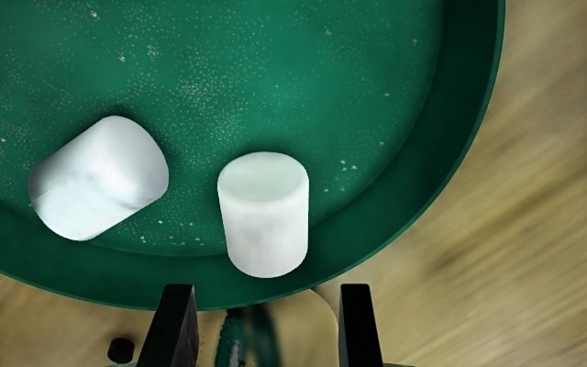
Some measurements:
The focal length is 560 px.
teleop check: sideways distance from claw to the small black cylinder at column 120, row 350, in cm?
My estimate is 6.8 cm left.
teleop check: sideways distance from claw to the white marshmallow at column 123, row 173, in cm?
My estimate is 4.0 cm left.
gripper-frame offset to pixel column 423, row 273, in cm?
In the end effector's own frame, reaching pixel column 423, row 273 takes a move of 5.9 cm right, 3.4 cm down and 6.7 cm forward.
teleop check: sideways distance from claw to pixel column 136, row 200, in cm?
My estimate is 3.8 cm left.
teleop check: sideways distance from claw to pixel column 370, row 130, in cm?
My estimate is 3.1 cm right.
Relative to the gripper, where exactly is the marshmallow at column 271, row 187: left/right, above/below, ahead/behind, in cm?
0.0 cm right, 2.3 cm up and 2.8 cm forward to reach the marshmallow at column 271, row 187.
